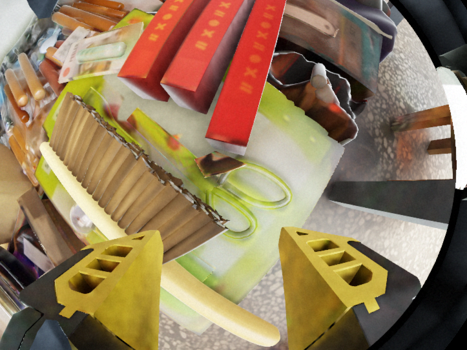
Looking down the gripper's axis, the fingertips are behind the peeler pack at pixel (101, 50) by 0.155 m.
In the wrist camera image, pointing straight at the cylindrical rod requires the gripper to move up.
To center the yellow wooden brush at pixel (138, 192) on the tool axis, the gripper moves 0.064 m to the left and 0.011 m down.
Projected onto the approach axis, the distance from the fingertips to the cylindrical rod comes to 0.104 m.
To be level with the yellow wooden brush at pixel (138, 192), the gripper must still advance 0.056 m.
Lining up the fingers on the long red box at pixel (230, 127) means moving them 0.007 m to the right and 0.039 m up.
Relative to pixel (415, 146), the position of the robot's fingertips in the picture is lower.
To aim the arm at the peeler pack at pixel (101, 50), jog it 0.140 m to the left and 0.117 m up.
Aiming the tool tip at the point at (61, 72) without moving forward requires 0.223 m to the left and 0.105 m up.
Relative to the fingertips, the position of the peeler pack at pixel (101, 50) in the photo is higher.
